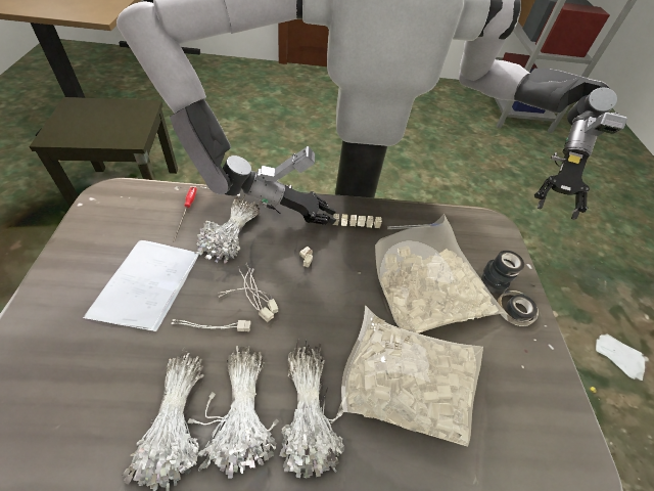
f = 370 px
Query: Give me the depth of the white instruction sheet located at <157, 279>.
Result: Approx. 81.3 cm
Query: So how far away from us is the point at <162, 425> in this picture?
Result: Approx. 60.6 cm
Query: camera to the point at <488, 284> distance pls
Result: Approx. 87.0 cm
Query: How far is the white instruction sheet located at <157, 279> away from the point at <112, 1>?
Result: Approx. 178.8 cm
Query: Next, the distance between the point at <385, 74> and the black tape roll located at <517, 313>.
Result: Approx. 60.0 cm
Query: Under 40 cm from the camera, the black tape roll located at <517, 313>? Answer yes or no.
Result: No
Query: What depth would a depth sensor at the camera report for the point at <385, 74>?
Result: Approx. 81.7 cm
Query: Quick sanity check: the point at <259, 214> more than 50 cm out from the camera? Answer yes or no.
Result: Yes
